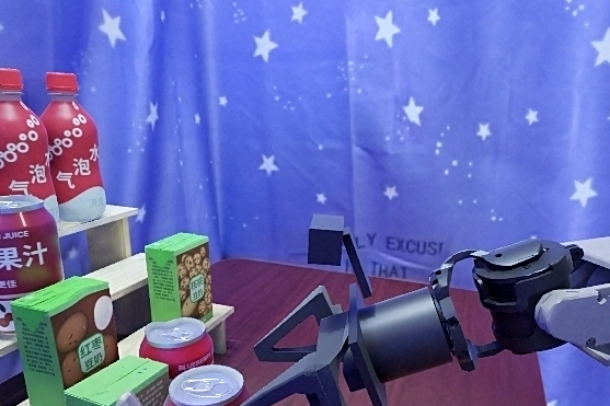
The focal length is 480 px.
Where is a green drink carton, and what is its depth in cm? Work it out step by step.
Location: (185, 289)
Edges: (147, 281), (211, 277)
Size in the image = sqrt((211 - 147)^2 + (281 - 277)^2) = 64 px
Physical size ≈ 7.3 cm
Depth = focal length * physical size / size in the image = 480 * 7.3 / 64 = 54.8 cm
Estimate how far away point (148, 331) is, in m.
0.45
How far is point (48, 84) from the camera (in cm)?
50.9
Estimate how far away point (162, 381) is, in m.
0.40
